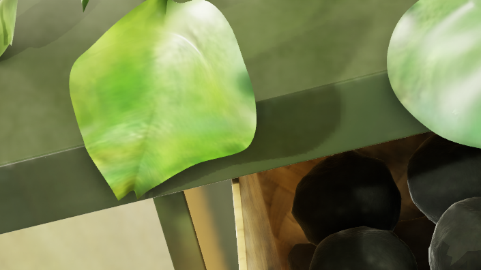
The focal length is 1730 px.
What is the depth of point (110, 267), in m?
1.35
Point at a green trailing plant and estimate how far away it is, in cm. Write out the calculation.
Location: (144, 99)
Endpoints: (79, 128), (241, 54)
Size in pixels = √((241 - 79)² + (128 - 54)²) = 178 px
True size ≈ 8.5 cm
Depth = focal length · true size / size in pixels = 1730 · 8.5 / 178 = 82.6 cm
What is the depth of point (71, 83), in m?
0.79
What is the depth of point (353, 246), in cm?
90.4
